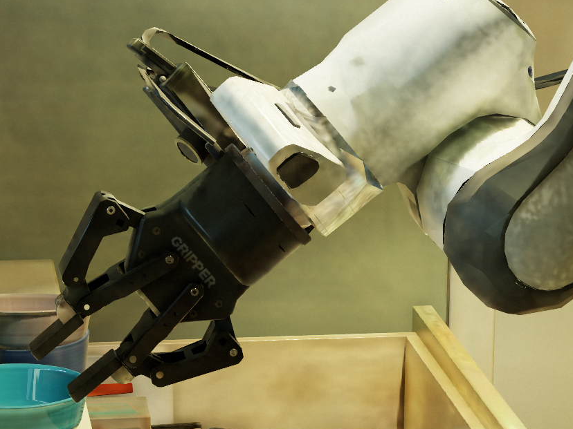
[INFO] pixel 309,280 depth: 8.5 feet
[INFO] straight-line distance pixel 259,164 to pixel 407,12: 0.4 feet
[INFO] pixel 390,347 observed depth: 8.4 feet
[INFO] pixel 259,164 camera depth: 5.2 feet
